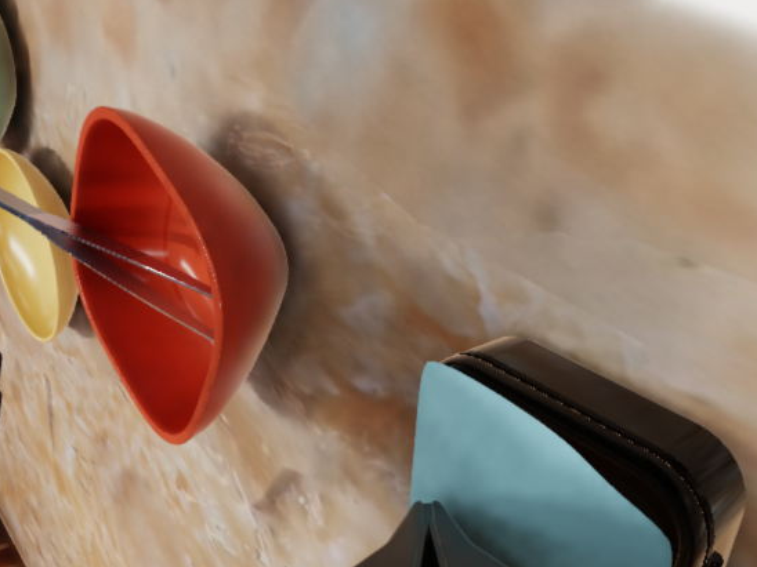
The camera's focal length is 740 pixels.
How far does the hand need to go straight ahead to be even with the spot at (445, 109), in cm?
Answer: 0.7 centimeters
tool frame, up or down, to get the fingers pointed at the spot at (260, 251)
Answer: up
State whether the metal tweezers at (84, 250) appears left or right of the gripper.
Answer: left
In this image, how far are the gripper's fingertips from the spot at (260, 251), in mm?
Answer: 89 millimeters
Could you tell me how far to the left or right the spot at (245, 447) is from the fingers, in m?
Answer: left 0.068 meters
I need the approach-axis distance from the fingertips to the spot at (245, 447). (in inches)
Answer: 4.8 inches
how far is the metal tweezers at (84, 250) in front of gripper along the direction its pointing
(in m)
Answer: 0.086 meters
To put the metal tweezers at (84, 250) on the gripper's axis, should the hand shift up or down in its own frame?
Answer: up
